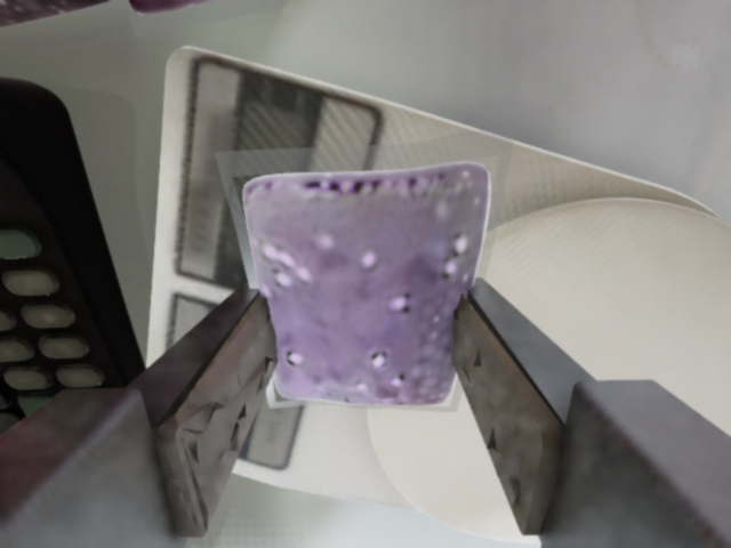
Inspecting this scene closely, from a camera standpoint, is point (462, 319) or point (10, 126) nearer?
point (462, 319)

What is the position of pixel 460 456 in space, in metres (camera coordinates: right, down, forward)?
(0.035, 0.066, 0.128)

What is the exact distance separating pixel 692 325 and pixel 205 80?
0.532 ft

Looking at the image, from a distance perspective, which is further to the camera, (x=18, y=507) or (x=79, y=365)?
(x=79, y=365)

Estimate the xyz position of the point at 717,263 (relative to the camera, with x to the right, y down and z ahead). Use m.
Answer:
(0.102, -0.003, 0.102)

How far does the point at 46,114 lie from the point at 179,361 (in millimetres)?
117

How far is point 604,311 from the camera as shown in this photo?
10.8cm

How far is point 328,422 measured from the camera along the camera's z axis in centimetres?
13.4

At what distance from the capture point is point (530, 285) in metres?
0.104

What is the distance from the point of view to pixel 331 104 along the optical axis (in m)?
0.096

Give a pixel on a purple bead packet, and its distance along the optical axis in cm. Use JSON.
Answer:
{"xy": [409, 248], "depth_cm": 5.8}

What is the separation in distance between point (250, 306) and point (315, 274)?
0.042ft

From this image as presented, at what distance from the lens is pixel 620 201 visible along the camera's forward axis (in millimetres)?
97

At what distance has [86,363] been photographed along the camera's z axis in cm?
13.9

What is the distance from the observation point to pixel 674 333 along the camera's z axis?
0.111 metres

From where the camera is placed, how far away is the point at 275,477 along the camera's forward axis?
0.143 meters

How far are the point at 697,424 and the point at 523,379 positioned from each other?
0.015 meters

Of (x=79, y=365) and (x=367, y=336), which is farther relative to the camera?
(x=79, y=365)
